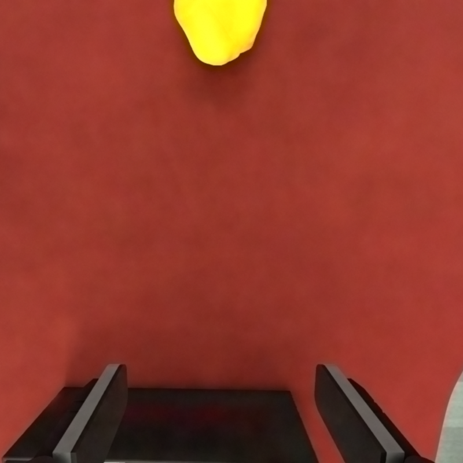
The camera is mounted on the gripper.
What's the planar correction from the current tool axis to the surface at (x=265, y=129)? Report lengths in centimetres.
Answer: Right 4.8 centimeters and up 15.0 centimeters
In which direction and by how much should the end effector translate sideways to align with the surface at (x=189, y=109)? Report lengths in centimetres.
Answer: Left 2.4 centimeters
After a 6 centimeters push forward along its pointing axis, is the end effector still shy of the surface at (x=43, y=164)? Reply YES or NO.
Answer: YES
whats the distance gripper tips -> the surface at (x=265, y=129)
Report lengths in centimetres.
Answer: 20.1 centimeters
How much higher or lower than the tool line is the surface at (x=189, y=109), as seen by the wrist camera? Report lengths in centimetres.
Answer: Up 16.9 centimeters
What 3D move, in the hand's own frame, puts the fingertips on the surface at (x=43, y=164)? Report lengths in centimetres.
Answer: Left 16.7 centimeters, up 11.8 centimeters and forward 12.5 centimeters
